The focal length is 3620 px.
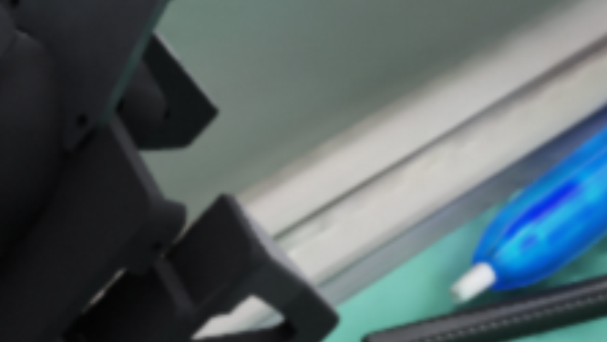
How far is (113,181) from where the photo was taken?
0.823 metres

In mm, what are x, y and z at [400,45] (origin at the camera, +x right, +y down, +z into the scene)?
(33, -43, 1234)

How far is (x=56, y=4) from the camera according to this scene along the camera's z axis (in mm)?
842

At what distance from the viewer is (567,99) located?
1168mm

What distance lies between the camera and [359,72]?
1.221m

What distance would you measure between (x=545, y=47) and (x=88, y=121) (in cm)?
38.7

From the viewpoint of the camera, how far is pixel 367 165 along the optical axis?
1.138 meters

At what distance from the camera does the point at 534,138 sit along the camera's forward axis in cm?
115.1

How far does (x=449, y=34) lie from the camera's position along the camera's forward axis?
1.239 m

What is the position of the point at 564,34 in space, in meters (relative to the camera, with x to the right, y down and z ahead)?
(0.086, -0.045, 1.198)

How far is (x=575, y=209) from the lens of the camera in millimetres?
1116

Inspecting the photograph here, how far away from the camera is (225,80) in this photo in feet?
3.988

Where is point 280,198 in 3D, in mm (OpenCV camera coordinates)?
(-7, 8, 1124)
